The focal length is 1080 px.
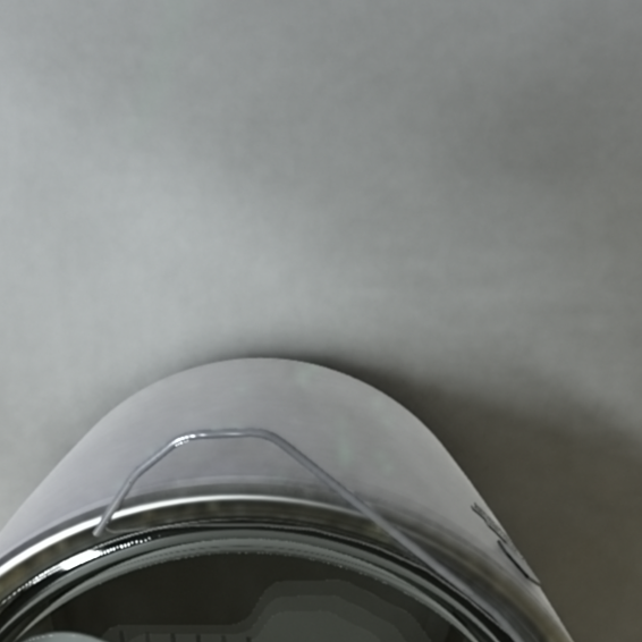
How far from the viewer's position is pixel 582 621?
0.21 metres

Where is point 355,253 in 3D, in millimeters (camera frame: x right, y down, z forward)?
(6, -13, 204)

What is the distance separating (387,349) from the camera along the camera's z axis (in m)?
0.21

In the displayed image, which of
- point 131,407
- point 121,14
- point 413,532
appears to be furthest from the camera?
point 121,14

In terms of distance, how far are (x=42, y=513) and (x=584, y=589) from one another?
128 mm

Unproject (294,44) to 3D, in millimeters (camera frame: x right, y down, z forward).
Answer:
(-5, -50, 198)

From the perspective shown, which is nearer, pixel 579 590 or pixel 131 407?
pixel 131 407

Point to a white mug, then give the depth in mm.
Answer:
(360, 461), 129 mm

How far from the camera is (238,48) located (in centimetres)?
19.8

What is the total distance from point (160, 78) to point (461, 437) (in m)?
0.09

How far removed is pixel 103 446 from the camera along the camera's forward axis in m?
0.15

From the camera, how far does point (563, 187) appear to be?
203 millimetres

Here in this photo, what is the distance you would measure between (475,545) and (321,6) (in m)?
0.12

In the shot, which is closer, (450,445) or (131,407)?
(131,407)

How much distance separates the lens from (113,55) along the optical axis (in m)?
0.20

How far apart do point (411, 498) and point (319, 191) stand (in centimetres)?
9.3

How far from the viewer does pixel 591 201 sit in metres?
0.20

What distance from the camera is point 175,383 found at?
0.18 meters
